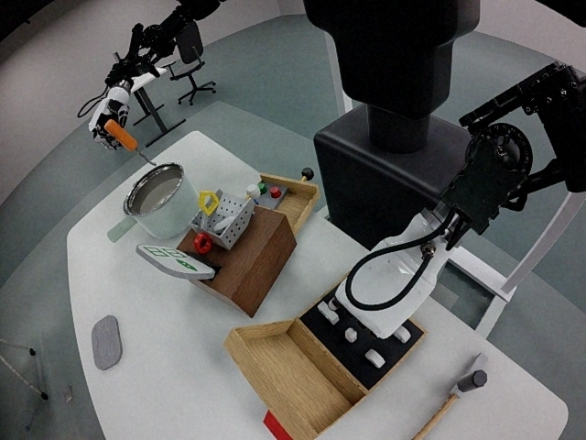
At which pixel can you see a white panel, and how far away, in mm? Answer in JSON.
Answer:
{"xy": [175, 263], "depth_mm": 326}

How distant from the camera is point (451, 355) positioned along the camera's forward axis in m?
0.297

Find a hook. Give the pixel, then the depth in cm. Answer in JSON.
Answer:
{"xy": [124, 138], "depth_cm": 43.0}

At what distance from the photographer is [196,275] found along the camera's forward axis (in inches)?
12.40

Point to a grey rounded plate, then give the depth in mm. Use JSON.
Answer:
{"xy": [103, 337], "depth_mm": 426}

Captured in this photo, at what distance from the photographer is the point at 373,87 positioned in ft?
1.501

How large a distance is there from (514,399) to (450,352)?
0.129 metres

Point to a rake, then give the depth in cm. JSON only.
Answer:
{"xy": [473, 378], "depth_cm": 22.0}

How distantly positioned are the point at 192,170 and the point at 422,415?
0.749 metres

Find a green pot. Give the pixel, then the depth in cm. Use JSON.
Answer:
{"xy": [168, 184], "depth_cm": 62.4}

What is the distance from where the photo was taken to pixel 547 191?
1.273 metres

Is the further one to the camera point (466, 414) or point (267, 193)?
point (267, 193)

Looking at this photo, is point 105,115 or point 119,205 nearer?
point 105,115

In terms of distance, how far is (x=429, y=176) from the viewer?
0.503m

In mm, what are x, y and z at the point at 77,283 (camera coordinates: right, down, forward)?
(-578, 170, 551)

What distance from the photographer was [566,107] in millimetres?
116

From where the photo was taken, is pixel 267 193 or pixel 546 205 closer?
pixel 267 193

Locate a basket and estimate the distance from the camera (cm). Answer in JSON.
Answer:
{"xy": [208, 213], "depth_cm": 37.2}

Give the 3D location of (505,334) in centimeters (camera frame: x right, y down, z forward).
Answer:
(99.1, 53.0, 90.9)

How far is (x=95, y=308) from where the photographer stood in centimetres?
48.7

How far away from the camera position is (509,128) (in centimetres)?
17.0

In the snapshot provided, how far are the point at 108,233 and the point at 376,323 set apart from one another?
1.870ft

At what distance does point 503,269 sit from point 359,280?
52.56 inches
